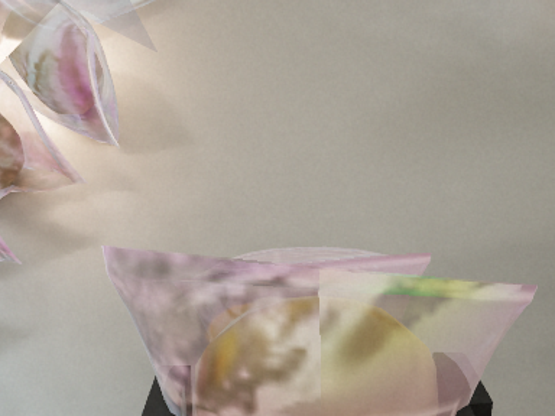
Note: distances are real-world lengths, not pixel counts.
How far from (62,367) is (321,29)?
21.3 centimetres

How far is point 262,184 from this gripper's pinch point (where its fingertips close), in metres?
0.159

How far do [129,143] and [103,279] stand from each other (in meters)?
0.072

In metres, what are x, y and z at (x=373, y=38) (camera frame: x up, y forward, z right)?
(0.088, 0.359, 0.050)

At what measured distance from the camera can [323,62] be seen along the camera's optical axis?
0.349 metres

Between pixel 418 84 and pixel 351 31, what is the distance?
0.050 m

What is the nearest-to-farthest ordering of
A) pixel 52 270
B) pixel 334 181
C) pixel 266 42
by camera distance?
pixel 52 270, pixel 334 181, pixel 266 42

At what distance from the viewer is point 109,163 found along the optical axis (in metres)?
0.314

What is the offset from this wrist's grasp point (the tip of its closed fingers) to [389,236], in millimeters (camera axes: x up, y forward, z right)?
(30, 134, 39)

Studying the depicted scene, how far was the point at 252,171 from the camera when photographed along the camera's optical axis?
31.0cm

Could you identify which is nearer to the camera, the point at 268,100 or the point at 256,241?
the point at 256,241

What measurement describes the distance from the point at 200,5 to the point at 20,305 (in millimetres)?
191

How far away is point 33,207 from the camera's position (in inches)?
11.83

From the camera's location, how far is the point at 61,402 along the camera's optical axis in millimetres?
251

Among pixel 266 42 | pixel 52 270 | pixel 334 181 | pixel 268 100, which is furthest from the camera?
pixel 266 42

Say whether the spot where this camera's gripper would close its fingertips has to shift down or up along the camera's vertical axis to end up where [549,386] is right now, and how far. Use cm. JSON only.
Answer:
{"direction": "down", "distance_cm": 2.4}

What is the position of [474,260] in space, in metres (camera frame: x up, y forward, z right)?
(-0.022, 0.283, 0.081)

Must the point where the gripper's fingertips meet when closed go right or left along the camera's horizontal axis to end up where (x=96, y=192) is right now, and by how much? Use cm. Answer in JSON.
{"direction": "left", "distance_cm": 8.8}

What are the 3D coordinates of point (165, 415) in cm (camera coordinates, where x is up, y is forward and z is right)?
(-4.2, 13.9, -2.3)

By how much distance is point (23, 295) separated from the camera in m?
0.276

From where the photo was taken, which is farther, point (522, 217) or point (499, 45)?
point (499, 45)

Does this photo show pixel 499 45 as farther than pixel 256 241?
Yes

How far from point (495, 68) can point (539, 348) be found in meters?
0.150

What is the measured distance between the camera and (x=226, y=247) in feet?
0.943

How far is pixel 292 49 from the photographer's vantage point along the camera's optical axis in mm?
355

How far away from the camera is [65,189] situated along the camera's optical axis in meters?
0.306

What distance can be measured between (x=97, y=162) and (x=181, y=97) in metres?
0.053
